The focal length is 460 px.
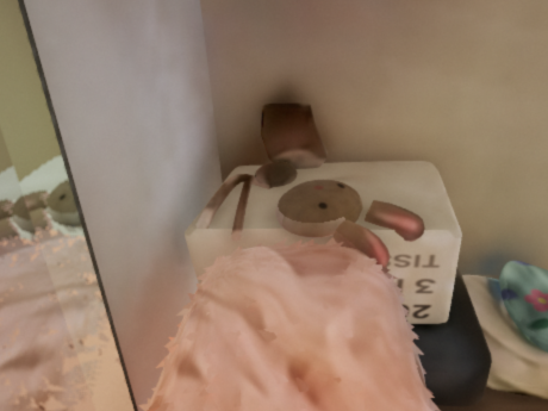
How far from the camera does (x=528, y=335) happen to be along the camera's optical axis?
1.006 feet

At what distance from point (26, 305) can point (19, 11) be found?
8.9 cm

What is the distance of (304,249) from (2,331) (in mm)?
130

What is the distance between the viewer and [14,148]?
0.138m

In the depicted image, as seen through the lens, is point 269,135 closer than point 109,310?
No

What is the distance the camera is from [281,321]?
7.60 inches

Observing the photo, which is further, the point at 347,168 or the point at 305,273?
the point at 347,168

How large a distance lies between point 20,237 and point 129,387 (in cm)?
10.3

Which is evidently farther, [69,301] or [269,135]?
[269,135]

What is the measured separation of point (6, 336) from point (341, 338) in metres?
0.119

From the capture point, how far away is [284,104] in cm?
34.2

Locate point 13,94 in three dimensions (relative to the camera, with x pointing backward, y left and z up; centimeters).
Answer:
(-13.7, 7.7, 3.3)

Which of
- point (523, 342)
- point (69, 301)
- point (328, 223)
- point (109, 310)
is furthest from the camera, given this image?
point (523, 342)

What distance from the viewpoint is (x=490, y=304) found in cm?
32.7

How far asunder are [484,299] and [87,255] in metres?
0.277

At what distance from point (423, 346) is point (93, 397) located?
0.193 metres

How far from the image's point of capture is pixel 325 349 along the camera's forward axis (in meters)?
0.187

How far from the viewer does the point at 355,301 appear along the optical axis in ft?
0.639

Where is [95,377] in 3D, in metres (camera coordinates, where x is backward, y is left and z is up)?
(-0.183, 0.071, -0.068)

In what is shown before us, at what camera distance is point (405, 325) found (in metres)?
0.211

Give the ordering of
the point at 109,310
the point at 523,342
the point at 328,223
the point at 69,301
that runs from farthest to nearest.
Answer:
the point at 523,342
the point at 328,223
the point at 109,310
the point at 69,301

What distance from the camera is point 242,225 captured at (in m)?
0.270

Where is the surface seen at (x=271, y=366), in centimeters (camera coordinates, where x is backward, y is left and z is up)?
(-18.3, 0.1, -6.4)
